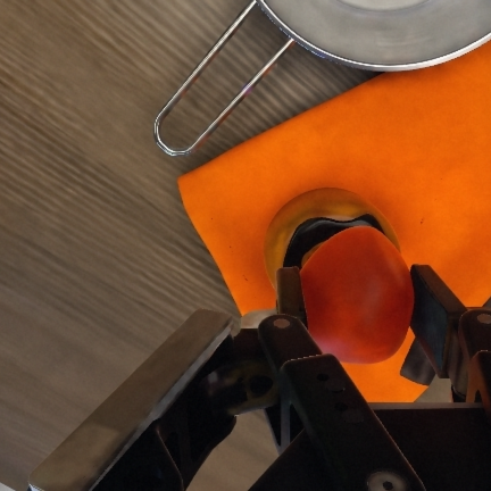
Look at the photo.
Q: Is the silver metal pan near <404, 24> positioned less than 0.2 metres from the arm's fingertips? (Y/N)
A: Y
